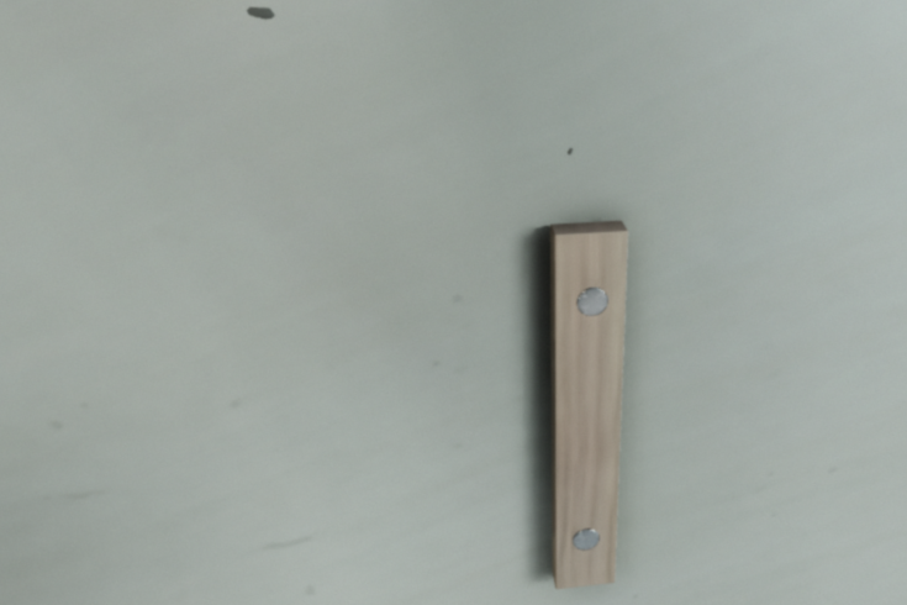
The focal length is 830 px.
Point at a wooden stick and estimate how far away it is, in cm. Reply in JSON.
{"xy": [594, 284], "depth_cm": 19.7}
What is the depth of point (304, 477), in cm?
22.0
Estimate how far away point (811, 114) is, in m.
0.192
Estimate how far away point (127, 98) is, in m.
0.173
